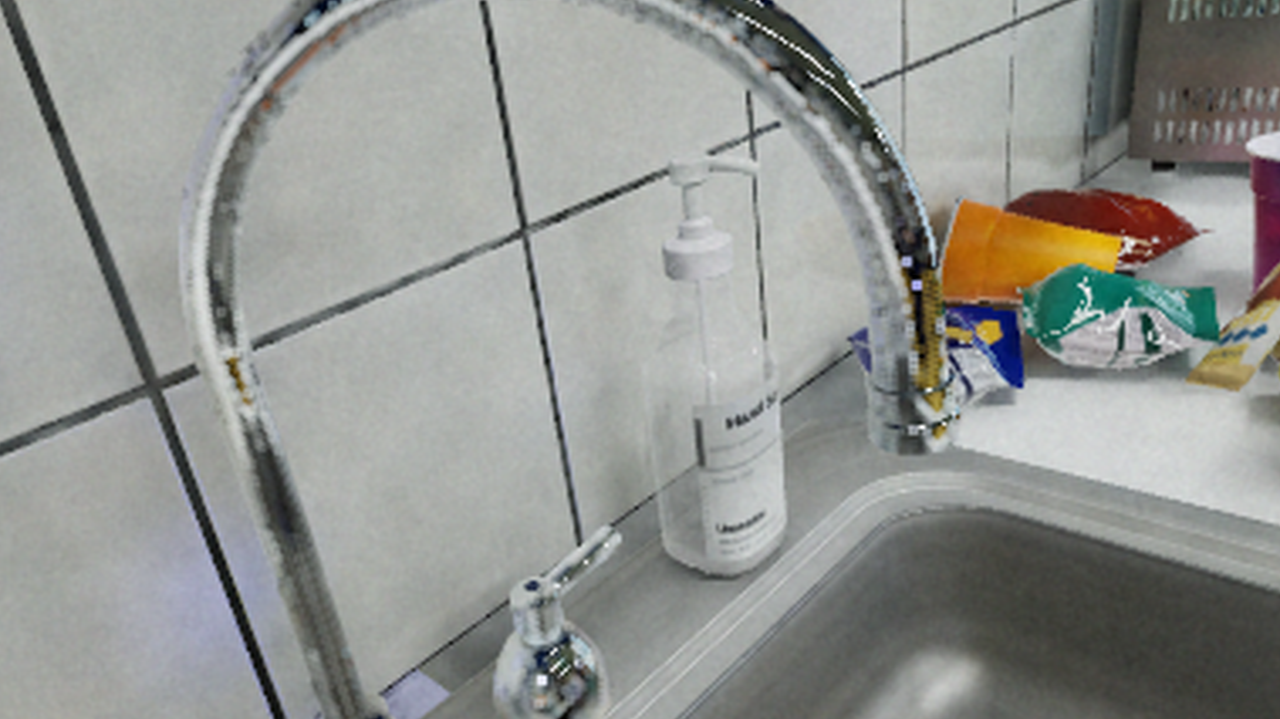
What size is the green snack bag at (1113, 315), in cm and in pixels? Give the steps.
Physical size ≈ 12.4 cm
Endpoints: (1024, 315), (1214, 315)
Size in pixels = 1214 - 1024 = 190 px
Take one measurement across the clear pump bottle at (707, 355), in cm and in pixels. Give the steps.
Physical size ≈ 22.4 cm
Endpoints: (691, 152), (726, 573)
Size in pixels = sqrt((726 - 691)^2 + (573 - 152)^2) = 422 px
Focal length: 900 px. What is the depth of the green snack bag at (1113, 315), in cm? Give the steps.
Depth = focal length * physical size / size in pixels = 900 * 12.4 / 190 = 58.7 cm
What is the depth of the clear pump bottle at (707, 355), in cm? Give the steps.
Depth = focal length * physical size / size in pixels = 900 * 22.4 / 422 = 47.8 cm
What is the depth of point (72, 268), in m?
0.33
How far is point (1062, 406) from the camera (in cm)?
60.4
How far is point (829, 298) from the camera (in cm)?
68.7
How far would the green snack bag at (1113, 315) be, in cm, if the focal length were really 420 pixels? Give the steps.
Depth = focal length * physical size / size in pixels = 420 * 12.4 / 190 = 27.4 cm
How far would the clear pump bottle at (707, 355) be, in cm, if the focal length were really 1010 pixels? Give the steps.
Depth = focal length * physical size / size in pixels = 1010 * 22.4 / 422 = 53.6 cm
